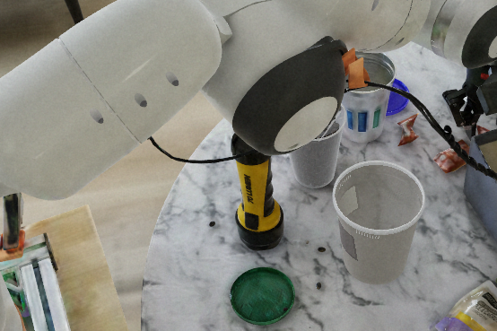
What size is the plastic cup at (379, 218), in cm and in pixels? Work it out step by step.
True size ≈ 16.5 cm
Opposite edges: (379, 160), (379, 284)
Size in the image = 284 - 160 = 124 px
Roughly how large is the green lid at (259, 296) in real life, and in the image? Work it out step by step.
True size ≈ 8.7 cm
Opposite edges: (229, 296), (294, 296)
Size in the image = 294 - 229 = 65 px
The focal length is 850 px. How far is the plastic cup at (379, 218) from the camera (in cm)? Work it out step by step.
Distance from the camera = focal length · true size / size in the image = 850 · 16.5 / 124 = 113.1 cm
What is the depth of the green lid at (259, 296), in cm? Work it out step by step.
Distance from the camera = focal length · true size / size in the image = 850 · 8.7 / 65 = 113.8 cm
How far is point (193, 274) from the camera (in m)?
1.169
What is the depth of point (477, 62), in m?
1.035
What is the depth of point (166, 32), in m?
0.657
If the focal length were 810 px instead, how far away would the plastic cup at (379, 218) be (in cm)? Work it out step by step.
Distance from the camera = focal length · true size / size in the image = 810 · 16.5 / 124 = 107.8 cm
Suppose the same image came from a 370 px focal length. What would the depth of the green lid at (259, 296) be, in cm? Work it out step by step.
Distance from the camera = focal length · true size / size in the image = 370 · 8.7 / 65 = 49.5 cm
